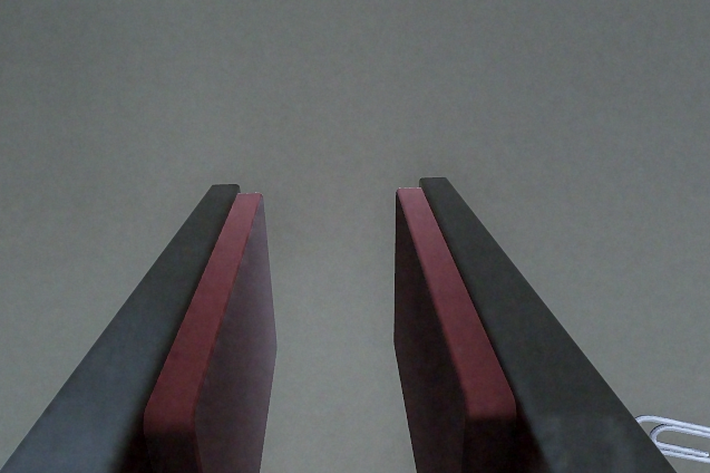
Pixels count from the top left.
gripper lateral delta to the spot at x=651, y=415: Right by 2.4 in.
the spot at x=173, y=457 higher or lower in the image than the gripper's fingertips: Lower.
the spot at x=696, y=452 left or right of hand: Right.
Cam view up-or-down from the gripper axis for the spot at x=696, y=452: Down.
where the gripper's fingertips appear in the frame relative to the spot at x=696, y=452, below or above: Above.
